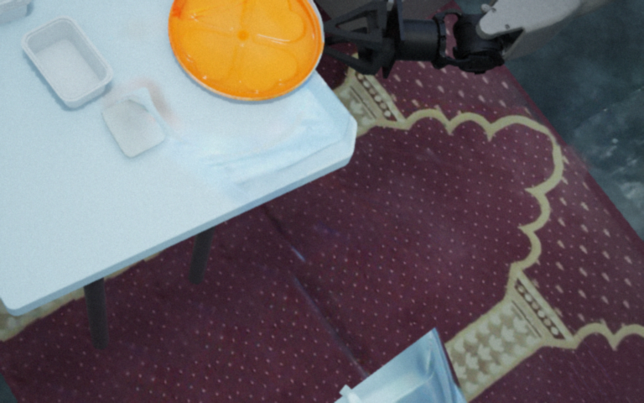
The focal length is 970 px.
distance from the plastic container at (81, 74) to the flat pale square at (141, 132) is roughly 0.11 metres
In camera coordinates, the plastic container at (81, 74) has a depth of 1.23 metres.
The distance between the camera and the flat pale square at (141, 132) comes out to 1.21 metres.
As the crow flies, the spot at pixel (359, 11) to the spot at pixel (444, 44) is 0.12 metres.
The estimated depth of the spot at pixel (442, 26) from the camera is 1.31 metres.
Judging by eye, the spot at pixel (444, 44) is 1.30 metres from the camera.
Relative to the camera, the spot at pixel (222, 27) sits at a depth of 1.28 metres.
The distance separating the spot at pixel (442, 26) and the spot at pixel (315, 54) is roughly 0.18 metres.
